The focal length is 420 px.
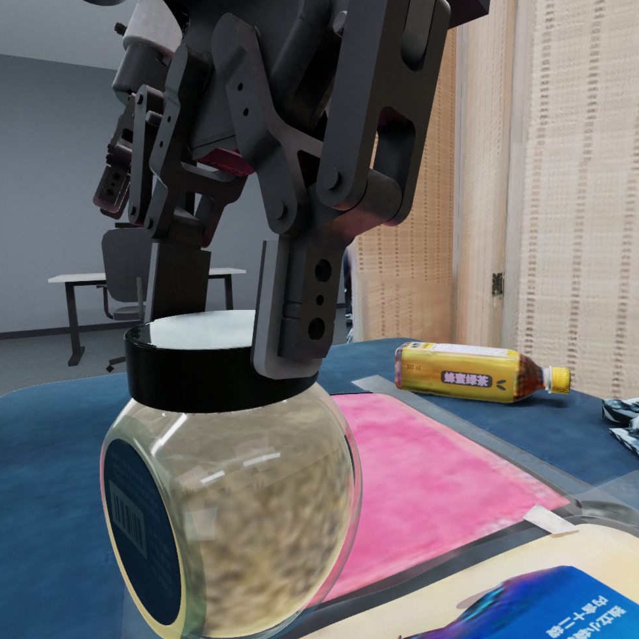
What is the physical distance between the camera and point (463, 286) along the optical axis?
1158mm

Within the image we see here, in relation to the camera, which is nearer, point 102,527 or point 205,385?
point 205,385

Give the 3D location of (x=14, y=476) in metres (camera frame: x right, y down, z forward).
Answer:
(-0.276, 0.141, 0.393)

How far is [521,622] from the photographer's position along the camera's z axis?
16.9 centimetres

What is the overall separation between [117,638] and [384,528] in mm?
168

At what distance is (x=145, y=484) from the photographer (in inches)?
4.89

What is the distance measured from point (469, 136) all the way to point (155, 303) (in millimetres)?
1156

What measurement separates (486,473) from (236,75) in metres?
0.36

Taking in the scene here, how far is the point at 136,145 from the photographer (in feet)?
0.58

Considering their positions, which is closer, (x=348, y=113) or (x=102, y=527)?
(x=348, y=113)

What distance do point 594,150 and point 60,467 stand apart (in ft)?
2.73

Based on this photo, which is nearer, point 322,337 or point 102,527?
point 322,337

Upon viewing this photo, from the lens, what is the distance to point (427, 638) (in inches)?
6.68

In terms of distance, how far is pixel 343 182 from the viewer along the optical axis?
0.09 m

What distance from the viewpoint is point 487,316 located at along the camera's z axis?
84.5 centimetres

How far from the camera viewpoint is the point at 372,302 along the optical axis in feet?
3.10

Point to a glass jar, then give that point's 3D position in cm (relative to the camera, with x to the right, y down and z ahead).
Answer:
(222, 519), at (-2.5, 5.2, 11.3)

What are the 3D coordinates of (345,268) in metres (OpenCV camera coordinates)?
(0.055, -0.107, 0.873)
